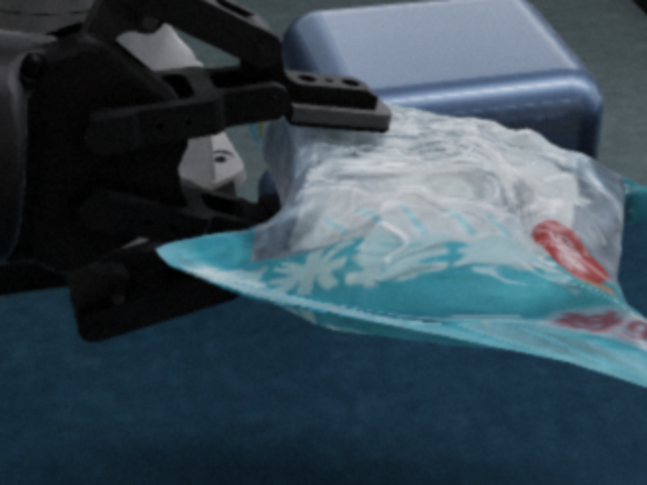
The snack bag at <501, 241> appears at a camera distance of 375 mm.
Point <88, 139> sits 403 mm from the camera.
Point <558, 300> sits 360 mm from the camera.
The nearer to the camera, of point <460, 321> and point <30, 184>, is point <460, 321>.
